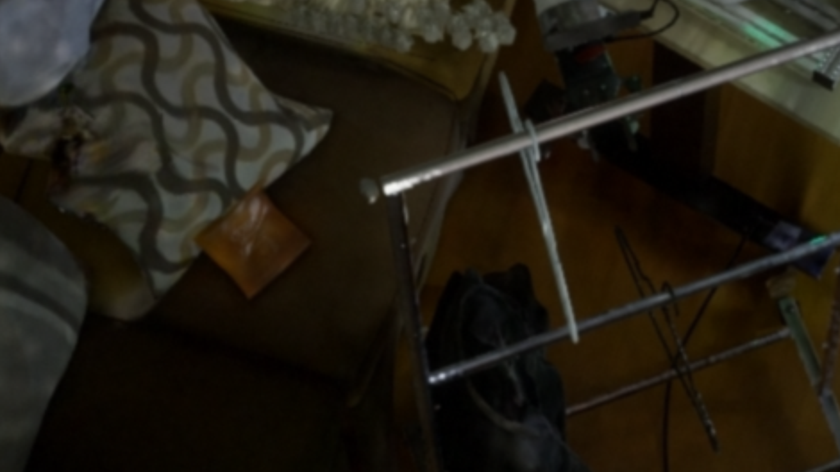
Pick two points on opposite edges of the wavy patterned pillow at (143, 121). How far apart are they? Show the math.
Physical span ≈ 38.5 cm
Endpoints: (60, 209), (225, 37)
Span in the image = √((225 − 60)² + (209 − 37)²) = 238 px
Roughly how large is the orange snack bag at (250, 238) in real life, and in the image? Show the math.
Physical span ≈ 13.6 cm
Endpoints: (223, 211), (282, 271)
Span in the image = √((282 − 223)² + (271 − 211)²) = 84 px
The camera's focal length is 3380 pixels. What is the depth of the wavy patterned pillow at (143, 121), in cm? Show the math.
Depth = focal length × physical span / span in the image = 3380 × 38.5 / 238 = 546.8 cm
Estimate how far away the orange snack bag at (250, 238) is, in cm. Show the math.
Depth = focal length × physical span / span in the image = 3380 × 13.6 / 84 = 547.2 cm
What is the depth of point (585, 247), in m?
6.105
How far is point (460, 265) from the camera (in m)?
6.078
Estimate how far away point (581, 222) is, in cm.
612.1
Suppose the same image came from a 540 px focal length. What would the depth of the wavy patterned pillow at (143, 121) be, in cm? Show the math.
Depth = focal length × physical span / span in the image = 540 × 38.5 / 238 = 87.4 cm
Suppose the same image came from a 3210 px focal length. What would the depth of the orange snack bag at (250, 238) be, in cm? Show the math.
Depth = focal length × physical span / span in the image = 3210 × 13.6 / 84 = 519.7 cm
